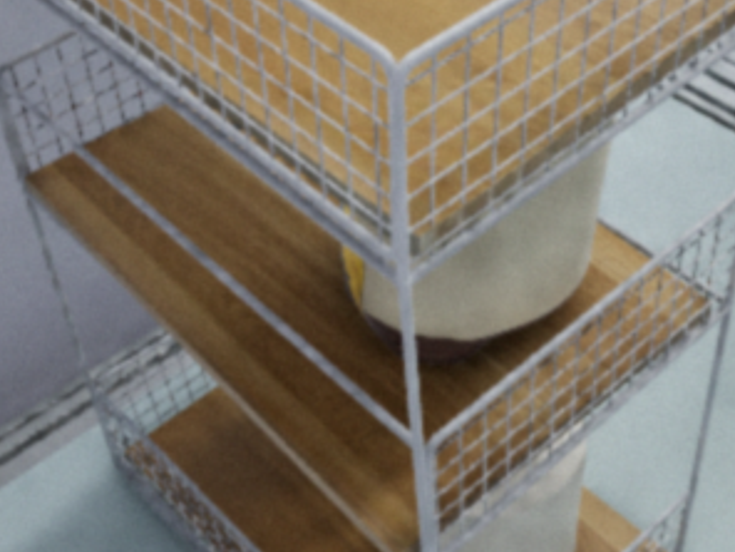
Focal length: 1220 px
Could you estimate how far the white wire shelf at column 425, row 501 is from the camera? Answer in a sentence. I'd estimate 0.445 m.
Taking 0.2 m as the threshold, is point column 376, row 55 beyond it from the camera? yes
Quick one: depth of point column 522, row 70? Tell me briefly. About 0.406 m.
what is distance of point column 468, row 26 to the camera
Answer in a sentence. I'd say 0.311 m.
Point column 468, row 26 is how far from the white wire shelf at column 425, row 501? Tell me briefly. About 0.197 m apart.
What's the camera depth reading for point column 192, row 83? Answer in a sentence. The depth is 0.421 m.
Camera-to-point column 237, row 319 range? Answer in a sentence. That's 0.557 m.
